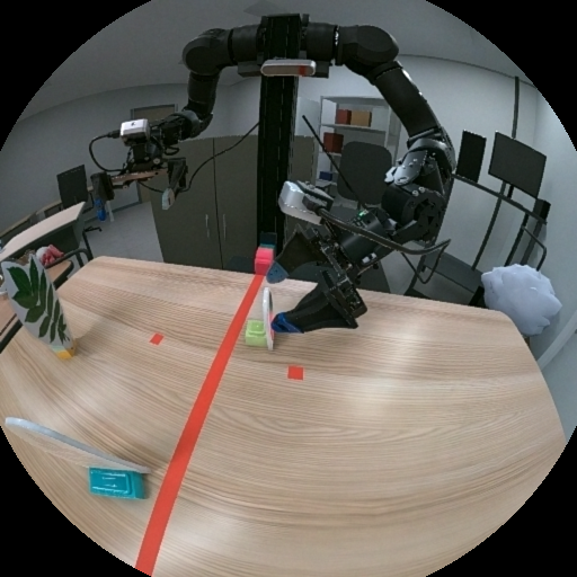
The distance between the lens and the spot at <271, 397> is 243 millimeters.
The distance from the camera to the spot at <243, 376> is 263 millimeters.
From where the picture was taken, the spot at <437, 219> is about 187 millimeters away.
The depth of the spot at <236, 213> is 1004 millimeters.
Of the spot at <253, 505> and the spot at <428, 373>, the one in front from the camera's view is the spot at <253, 505>.
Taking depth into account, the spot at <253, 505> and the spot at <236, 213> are 1062 millimeters apart.
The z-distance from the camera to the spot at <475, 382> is 244 millimeters.
